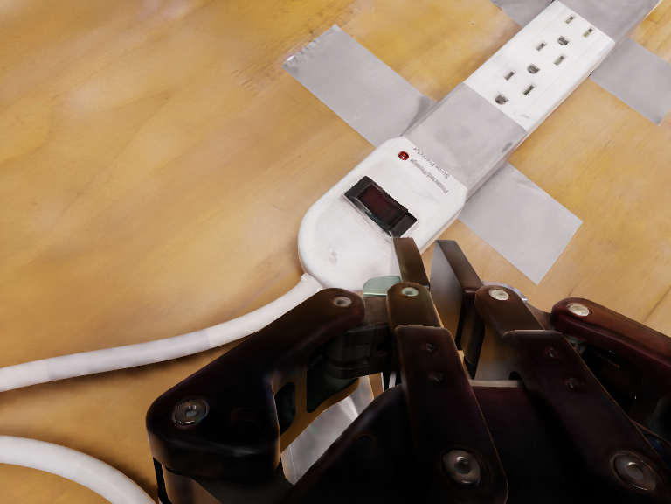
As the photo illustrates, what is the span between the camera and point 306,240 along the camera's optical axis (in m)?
0.20

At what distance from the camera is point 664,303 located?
22.6 cm

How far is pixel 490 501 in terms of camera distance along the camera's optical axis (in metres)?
0.06

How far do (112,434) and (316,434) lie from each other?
9.3cm

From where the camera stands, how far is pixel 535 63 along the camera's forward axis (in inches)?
9.44

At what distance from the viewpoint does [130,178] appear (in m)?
0.24

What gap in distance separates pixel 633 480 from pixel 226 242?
0.19 metres

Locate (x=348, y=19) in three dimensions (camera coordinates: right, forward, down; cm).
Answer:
(0.8, 28.0, -14.5)

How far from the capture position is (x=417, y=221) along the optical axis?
198mm

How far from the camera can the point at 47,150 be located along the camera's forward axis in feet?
0.79

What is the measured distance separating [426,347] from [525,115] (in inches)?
7.11

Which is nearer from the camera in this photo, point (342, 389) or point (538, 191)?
point (342, 389)

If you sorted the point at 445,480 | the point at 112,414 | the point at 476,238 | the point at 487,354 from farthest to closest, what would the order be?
the point at 476,238
the point at 112,414
the point at 487,354
the point at 445,480

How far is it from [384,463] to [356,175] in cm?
15.6

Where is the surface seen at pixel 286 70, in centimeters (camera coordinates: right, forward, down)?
(-2.9, 26.4, -10.7)

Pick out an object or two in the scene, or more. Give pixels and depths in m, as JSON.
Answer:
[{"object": "power strip switch", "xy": [392, 212], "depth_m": 0.197}, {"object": "duct tape", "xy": [498, 201], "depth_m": 0.241}, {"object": "white power cord", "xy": [257, 317], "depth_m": 0.202}]

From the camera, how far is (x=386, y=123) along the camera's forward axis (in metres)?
0.26
